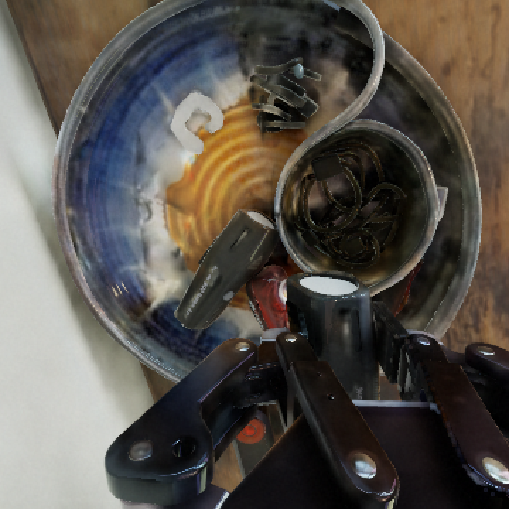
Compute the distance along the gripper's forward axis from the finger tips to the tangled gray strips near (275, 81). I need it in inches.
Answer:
2.5
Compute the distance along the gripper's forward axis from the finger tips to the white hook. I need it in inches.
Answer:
3.4
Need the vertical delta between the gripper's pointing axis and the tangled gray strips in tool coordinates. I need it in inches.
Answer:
up by 4.9
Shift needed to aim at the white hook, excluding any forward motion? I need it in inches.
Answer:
left by 3.7; up by 3.8
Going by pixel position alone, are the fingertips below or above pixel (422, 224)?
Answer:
below
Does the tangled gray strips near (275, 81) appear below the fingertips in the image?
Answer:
no
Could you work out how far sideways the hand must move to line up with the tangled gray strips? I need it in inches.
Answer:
left by 1.2
